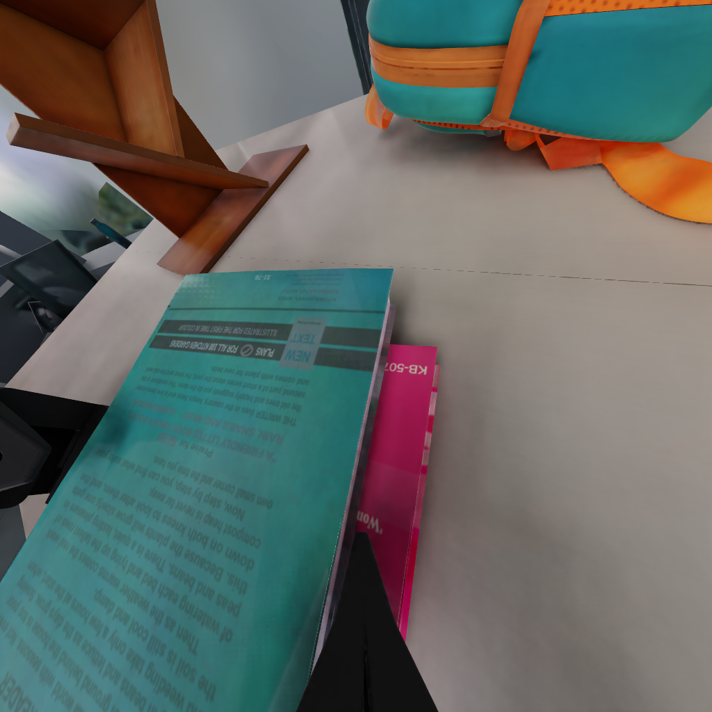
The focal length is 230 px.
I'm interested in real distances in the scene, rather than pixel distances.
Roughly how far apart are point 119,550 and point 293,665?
3.72 inches

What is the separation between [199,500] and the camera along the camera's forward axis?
10.3cm

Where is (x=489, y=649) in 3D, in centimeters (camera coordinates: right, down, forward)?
(5.7, 12.6, 9.9)

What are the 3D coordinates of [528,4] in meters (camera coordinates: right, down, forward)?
(0.090, -0.183, 0.120)

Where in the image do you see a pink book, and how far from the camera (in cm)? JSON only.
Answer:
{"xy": [414, 413], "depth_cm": 12.3}

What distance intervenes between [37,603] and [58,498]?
4.6 centimetres

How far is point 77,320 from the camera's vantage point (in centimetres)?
49.1

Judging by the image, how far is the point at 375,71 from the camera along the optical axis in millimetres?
202

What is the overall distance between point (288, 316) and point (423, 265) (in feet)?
0.43

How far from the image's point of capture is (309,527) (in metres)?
0.09

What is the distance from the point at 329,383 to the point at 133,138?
1.660ft

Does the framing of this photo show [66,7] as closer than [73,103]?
Yes

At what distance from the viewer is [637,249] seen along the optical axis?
144mm

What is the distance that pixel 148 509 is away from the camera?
10.9 cm

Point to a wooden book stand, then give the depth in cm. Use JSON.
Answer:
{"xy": [53, 65], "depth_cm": 28.4}

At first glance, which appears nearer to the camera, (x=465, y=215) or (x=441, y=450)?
(x=441, y=450)

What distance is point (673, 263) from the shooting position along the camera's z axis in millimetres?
134

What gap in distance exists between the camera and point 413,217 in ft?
0.77

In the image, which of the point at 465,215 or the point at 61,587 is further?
the point at 465,215
